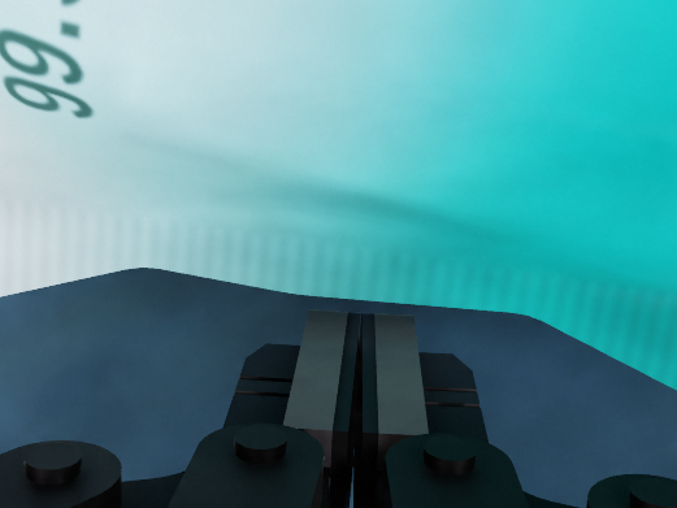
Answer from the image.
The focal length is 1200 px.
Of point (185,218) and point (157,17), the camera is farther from point (185,218).
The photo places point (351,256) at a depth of 141 millimeters.
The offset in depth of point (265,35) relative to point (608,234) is -23 millimeters.
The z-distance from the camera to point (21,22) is 111 millimeters.
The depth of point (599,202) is 120 millimeters.
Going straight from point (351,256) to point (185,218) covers 20 millimeters.
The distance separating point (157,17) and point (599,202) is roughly 47 millimeters.
